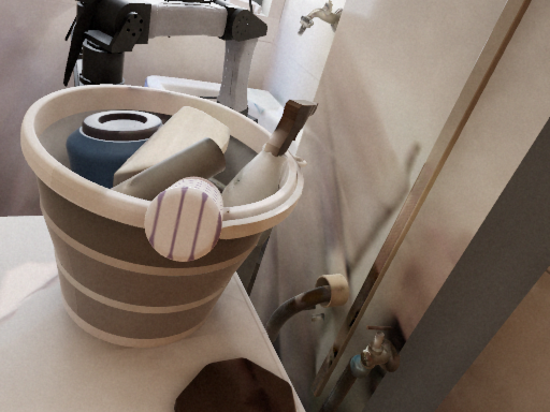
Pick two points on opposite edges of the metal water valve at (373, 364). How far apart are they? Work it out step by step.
Physical size: about 6.7 cm
Edges: (360, 378), (392, 344)
Size in the image = sqrt((392 - 360)^2 + (378 - 344)^2) = 47 px
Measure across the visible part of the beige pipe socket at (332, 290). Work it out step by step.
Physical size: about 4.8 cm
Edges: (330, 274), (334, 306)
Size in the image = sqrt((334 - 330)^2 + (306 - 274)^2) = 32 px
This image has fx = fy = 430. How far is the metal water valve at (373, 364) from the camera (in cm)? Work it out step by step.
Depth = focal length * physical size / size in the image = 430 * 6.7 / 47 = 61.3 cm
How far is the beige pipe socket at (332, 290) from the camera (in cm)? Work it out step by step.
Depth = focal length * physical size / size in the image = 430 * 4.8 / 32 = 64.5 cm
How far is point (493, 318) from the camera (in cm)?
61.6
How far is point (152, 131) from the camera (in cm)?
50.7
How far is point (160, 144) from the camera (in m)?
0.48
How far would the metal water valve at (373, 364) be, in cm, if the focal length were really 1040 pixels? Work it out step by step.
Depth = focal length * physical size / size in the image = 1040 * 6.7 / 47 = 148.3 cm
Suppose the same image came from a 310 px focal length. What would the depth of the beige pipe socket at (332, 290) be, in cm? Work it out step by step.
Depth = focal length * physical size / size in the image = 310 * 4.8 / 32 = 46.5 cm
